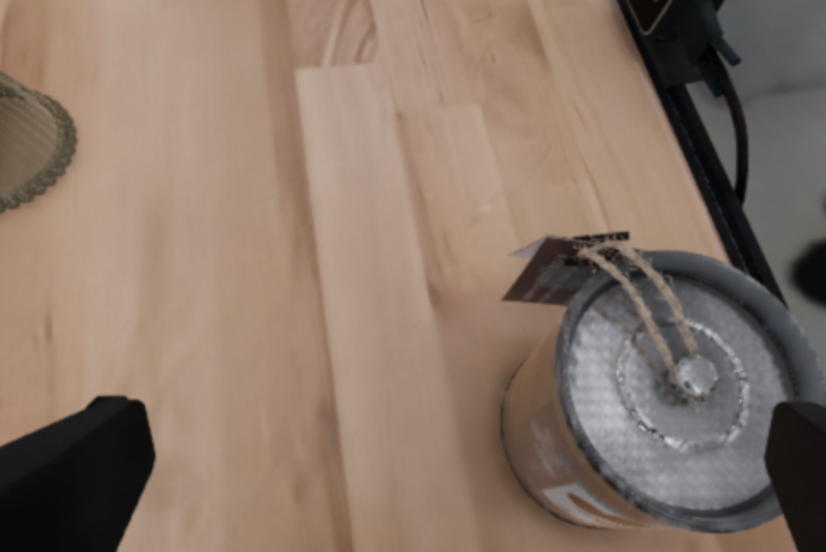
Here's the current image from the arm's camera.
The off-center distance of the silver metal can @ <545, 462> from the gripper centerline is 25 millimeters to the right.
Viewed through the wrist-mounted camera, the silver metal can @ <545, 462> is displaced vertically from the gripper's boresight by 73 millimeters down.
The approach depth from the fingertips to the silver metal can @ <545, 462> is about 83 millimeters.
